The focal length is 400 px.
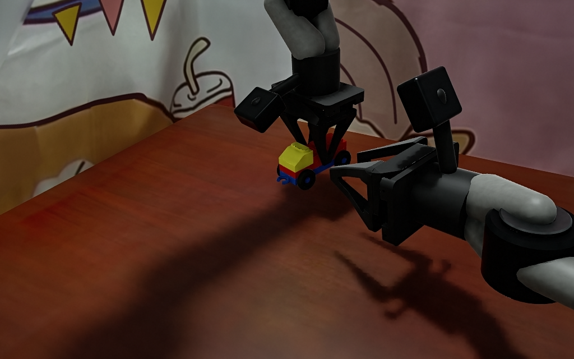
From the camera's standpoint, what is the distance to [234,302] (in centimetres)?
42.3

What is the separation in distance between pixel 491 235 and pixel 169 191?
0.462 metres

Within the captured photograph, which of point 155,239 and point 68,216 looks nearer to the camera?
point 155,239

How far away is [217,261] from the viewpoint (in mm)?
475

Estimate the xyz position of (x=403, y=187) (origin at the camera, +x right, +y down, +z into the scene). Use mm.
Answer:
(98, 7, 338)

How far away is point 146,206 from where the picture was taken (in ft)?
1.900

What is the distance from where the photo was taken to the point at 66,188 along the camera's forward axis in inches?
25.00

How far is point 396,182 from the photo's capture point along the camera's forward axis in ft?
1.078

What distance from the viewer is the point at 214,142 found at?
29.03 inches

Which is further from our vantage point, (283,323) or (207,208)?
(207,208)

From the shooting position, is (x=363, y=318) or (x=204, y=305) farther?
(x=204, y=305)

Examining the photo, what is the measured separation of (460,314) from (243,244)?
9.89 inches

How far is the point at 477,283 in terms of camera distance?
0.424 metres

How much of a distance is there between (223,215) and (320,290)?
186 mm

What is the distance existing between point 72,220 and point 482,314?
0.522m

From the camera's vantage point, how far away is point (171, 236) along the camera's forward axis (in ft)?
1.705

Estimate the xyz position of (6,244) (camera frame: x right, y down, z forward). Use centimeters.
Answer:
(-36.5, 8.4, 52.6)

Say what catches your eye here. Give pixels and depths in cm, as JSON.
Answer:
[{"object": "black wheel", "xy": [308, 171], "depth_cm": 50.5}]
